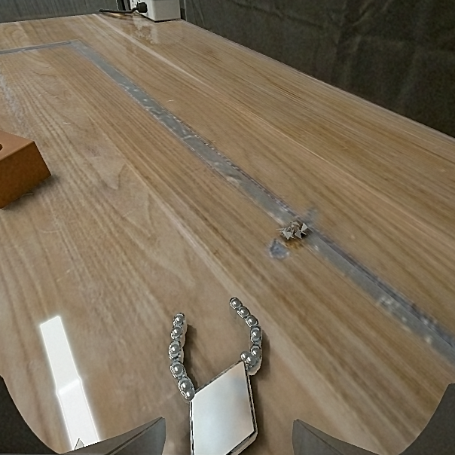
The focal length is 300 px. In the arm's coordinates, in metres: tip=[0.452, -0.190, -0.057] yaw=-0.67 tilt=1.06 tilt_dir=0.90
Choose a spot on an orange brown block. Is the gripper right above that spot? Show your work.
Orange brown block: pixel (4, 163)
Going straight down, the gripper lands at: (229, 430)
Gap right in the picture ≈ -0.190 m
Gap up in the picture ≈ 0.171 m
Picture right, in the arm's axes = (cos(yaw), sin(yaw)) = (cos(-0.67), sin(-0.67)) = (0.784, -0.621)
Picture up, in the arm's axes = (-sin(yaw), cos(yaw)) = (0.621, 0.784)
Move = gap right × picture right + gap up × picture up = -0.190 × (0.784, -0.621) + 0.171 × (0.621, 0.784) = (-0.043, 0.252) m
New position = tip + move = (0.452, -0.190) + (-0.043, 0.252) = (0.409, 0.062) m
Distance to move = √((-0.043)² + 0.252²) = 0.256 m
Lined up (within 0.02 m)? 0.256 ≥ 0.02, so no
